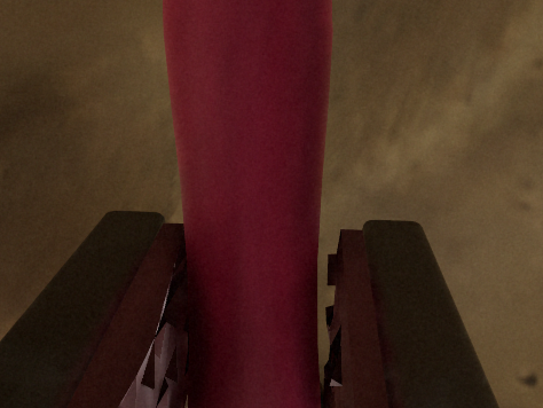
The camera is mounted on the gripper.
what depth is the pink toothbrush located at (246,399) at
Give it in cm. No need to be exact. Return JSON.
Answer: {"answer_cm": 6}
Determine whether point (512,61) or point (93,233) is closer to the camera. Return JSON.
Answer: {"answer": "point (93,233)"}
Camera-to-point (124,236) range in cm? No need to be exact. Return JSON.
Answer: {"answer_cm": 7}
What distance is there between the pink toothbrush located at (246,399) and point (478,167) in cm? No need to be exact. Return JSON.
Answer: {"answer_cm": 8}
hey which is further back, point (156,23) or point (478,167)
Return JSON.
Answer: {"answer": "point (156,23)"}
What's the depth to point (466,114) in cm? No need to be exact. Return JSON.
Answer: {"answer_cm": 13}
